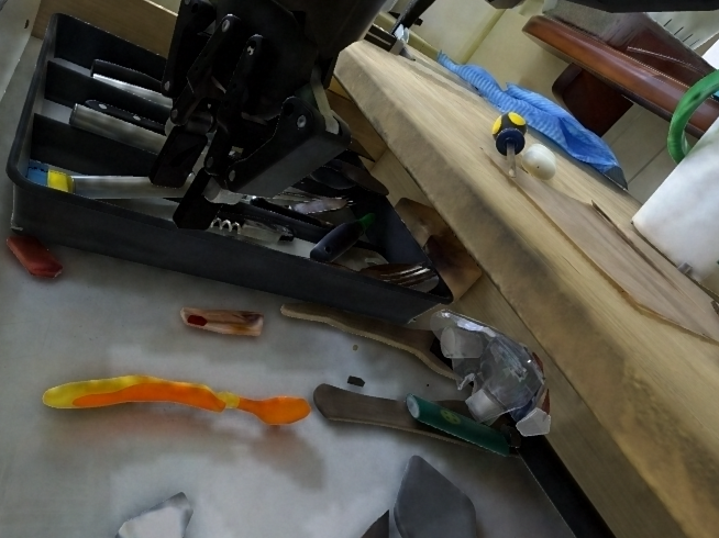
[request] The flat black strip @ <590, 535>: less than 60 cm from camera? Yes or no?
[reply] Yes.
[request] The grey spatula @ <445, 531> — depth in cm? Reply in plain English.
[reply] I'd say 35.2 cm.
[request] I want the one farther from the camera, the flat brown sheet @ <668, 304> or the dark flat utensil @ <328, 394>. Reply in plain English.
[reply] The farther one is the dark flat utensil.
[request] What's the distance from my viewpoint to the spot at pixel <561, 455> in cm? Reply in plain English.
[reply] 51.3 cm.
[request] what depth is the spot at pixel <96, 446> at
(Unit: cm) Reply in plain English.
[reply] Its depth is about 25.4 cm.
